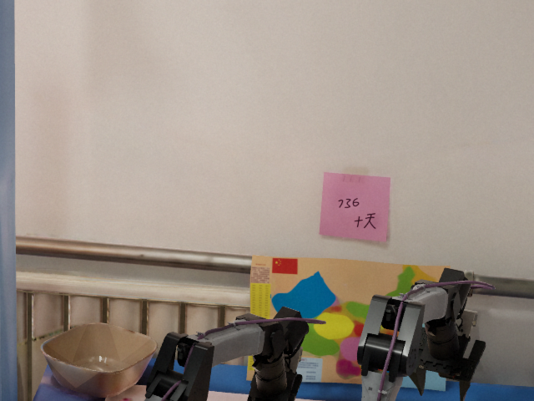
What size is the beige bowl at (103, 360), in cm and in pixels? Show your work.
True size ≈ 21.5 cm
Edge pixels: (42, 342), (143, 373)
Apparent size = sqrt((143 - 42)^2 + (373 - 342)^2) = 106 px
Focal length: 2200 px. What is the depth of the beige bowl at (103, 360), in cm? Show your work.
Depth = focal length * true size / apparent size = 2200 * 21.5 / 106 = 446.2 cm
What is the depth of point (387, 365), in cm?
376.1
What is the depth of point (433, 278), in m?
4.468
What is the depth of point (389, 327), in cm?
383.2
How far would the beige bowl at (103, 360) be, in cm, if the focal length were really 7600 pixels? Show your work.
Depth = focal length * true size / apparent size = 7600 * 21.5 / 106 = 1541.5 cm
